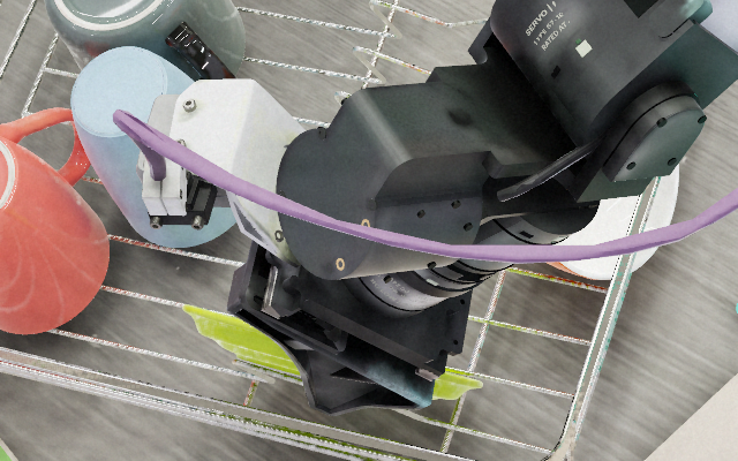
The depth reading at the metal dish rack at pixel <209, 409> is 113.6 cm.
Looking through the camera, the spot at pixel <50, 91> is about 131.2 cm away.
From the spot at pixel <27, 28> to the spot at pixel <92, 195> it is 12.6 cm.
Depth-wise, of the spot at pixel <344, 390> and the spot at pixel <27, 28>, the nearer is the spot at pixel <344, 390>.
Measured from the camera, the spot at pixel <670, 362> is 115.0 cm away.
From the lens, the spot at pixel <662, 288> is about 116.8 cm away.
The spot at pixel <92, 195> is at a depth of 127.5 cm.
